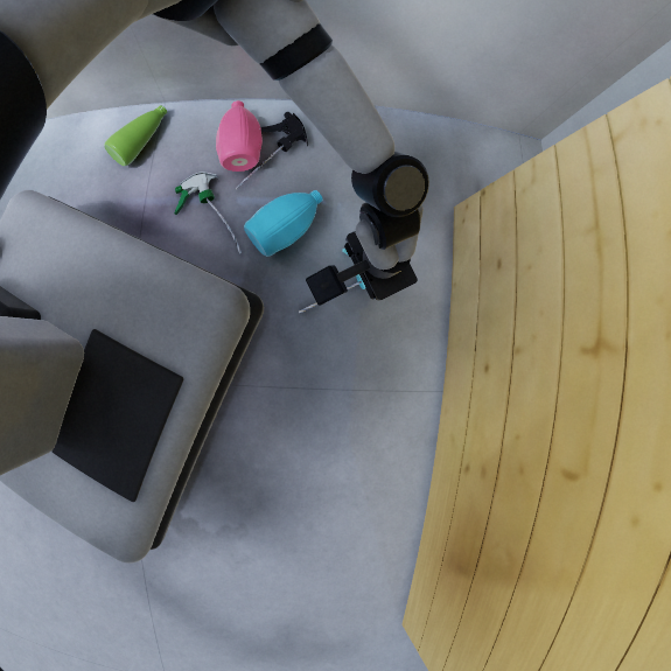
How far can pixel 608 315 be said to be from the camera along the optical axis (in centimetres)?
33.5

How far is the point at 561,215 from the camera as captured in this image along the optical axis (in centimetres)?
41.1

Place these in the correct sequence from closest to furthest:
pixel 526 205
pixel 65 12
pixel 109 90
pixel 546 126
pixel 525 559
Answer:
pixel 65 12 → pixel 525 559 → pixel 526 205 → pixel 109 90 → pixel 546 126

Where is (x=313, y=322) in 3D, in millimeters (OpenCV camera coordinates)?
(-40, -23, 690)

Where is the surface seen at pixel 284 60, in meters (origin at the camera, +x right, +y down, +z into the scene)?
(-0.039, -0.218, 0.249)

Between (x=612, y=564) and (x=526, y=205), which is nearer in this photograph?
(x=612, y=564)

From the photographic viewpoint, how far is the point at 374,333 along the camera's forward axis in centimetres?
70.2

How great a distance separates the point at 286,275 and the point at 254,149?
0.24 metres

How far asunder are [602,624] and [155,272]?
2.205 ft

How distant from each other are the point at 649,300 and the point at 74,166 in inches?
38.72

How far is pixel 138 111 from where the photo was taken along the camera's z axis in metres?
0.65

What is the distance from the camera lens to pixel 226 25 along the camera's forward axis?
0.748ft

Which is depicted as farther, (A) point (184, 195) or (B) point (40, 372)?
(A) point (184, 195)

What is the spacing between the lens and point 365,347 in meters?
0.70

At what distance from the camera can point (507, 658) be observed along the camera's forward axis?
1.175 ft

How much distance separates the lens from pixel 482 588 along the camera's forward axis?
46.2cm

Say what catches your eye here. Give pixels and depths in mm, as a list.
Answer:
- black trigger sprayer (293, 128): 670 mm
- pink spray bottle (233, 132): 595 mm
- blue spray bottle (264, 226): 600 mm
- green spray bottle (135, 133): 599 mm

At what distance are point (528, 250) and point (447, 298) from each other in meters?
0.25
